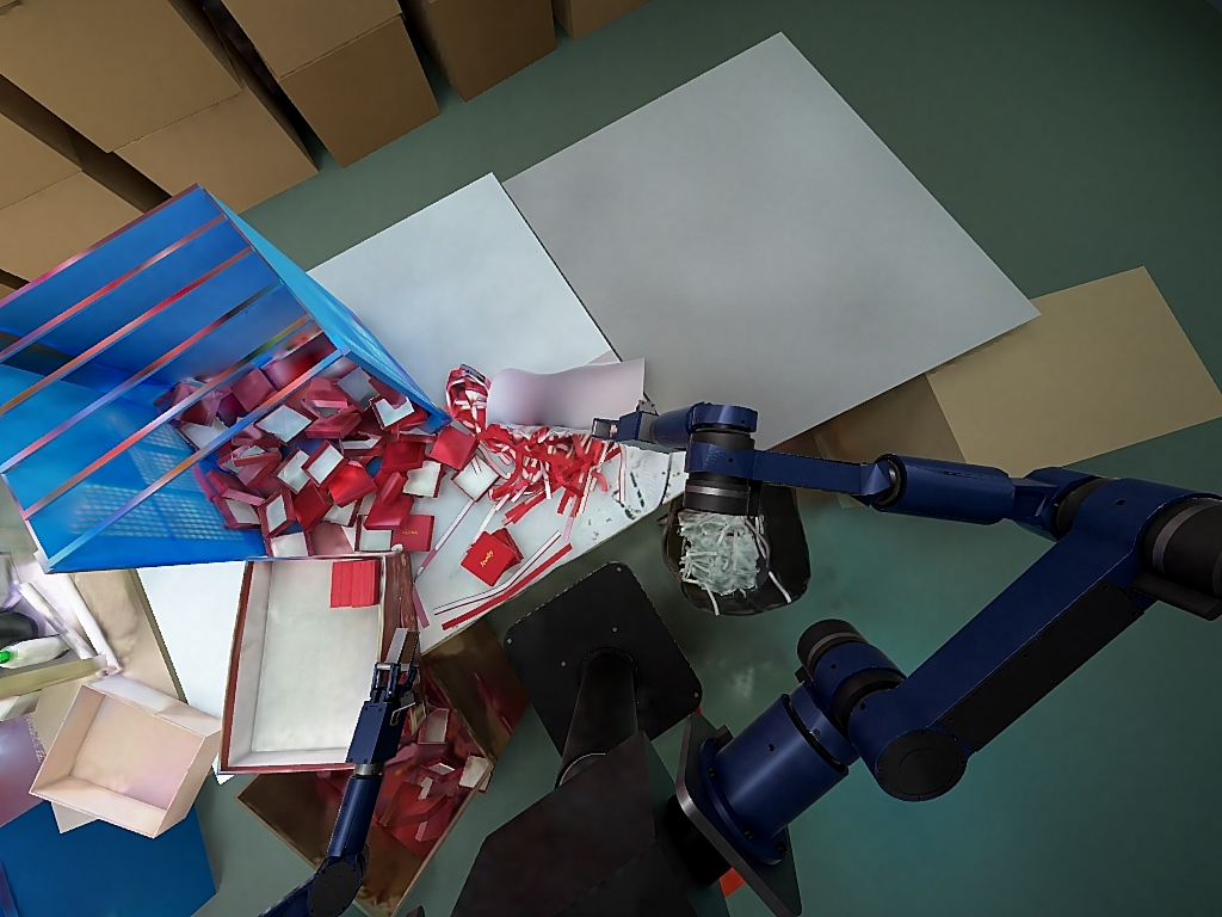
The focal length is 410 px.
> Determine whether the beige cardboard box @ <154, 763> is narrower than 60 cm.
yes
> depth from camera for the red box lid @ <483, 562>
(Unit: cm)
92.6 cm
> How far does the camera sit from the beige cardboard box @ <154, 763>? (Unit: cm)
93.9 cm
